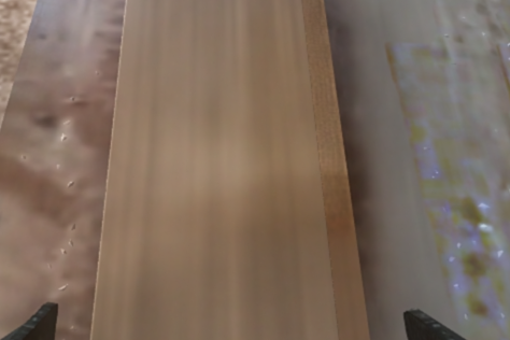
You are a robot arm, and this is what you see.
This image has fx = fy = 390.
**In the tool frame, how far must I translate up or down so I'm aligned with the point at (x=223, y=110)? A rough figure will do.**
up 0.06 m

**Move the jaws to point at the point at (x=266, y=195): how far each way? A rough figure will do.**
right 0.01 m, then up 0.03 m

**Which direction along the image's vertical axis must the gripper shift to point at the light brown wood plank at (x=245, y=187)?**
up

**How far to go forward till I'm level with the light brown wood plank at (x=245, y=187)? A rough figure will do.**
0.01 m

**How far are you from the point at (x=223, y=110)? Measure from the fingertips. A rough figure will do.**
0.06 m

